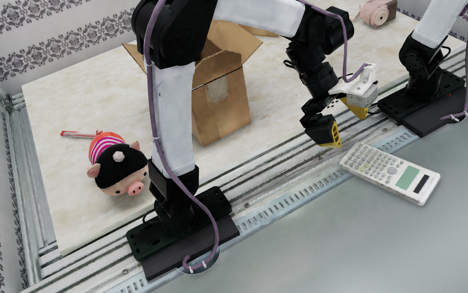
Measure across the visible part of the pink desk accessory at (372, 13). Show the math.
Physical span ≈ 11.1 cm
Opposite edges: (356, 13), (396, 13)
Span in the image = 396 - 356 = 40 px
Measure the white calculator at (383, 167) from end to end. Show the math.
Physical span ≈ 17.1 cm
Opposite edges: (348, 151), (432, 191)
Span in the image = √((432 - 348)² + (191 - 151)²) = 93 px
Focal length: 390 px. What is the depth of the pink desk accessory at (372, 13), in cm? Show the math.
Distance from the camera = focal length × physical span / span in the image = 390 × 11.1 / 40 = 108.2 cm
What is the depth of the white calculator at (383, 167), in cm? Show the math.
Distance from the camera = focal length × physical span / span in the image = 390 × 17.1 / 93 = 71.7 cm
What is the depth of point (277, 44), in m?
1.177
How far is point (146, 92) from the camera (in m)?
1.107
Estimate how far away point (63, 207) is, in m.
0.853
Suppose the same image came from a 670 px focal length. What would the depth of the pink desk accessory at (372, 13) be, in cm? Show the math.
Distance from the camera = focal length × physical span / span in the image = 670 × 11.1 / 40 = 185.9 cm
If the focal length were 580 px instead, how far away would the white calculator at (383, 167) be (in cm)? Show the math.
Distance from the camera = focal length × physical span / span in the image = 580 × 17.1 / 93 = 106.6 cm
